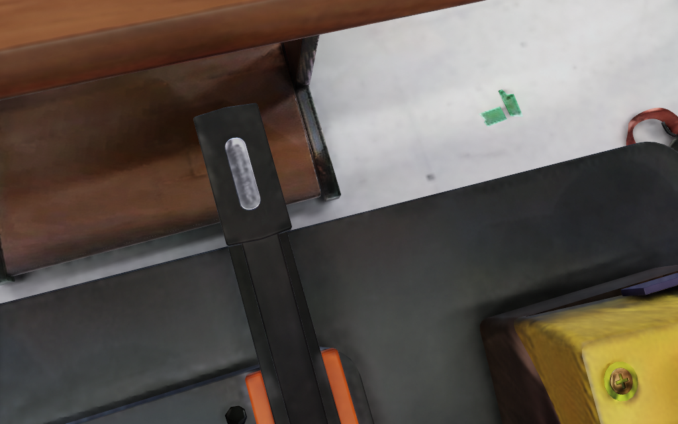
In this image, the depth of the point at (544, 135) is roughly 101.8cm.
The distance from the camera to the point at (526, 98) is 102.7cm.
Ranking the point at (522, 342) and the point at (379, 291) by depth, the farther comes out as the point at (379, 291).
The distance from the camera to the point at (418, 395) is 17.9cm.
